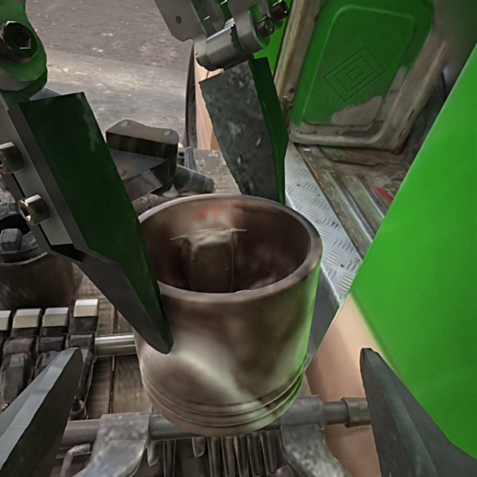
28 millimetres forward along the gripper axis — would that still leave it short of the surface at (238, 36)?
Yes.

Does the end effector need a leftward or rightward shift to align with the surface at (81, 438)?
Left.

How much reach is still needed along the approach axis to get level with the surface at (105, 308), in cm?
About 16.4 centimetres.

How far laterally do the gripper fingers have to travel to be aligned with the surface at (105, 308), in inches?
Left: 4.3 inches.

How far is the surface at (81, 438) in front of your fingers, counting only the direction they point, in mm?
About 42 millimetres.

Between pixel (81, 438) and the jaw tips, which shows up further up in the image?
The jaw tips.

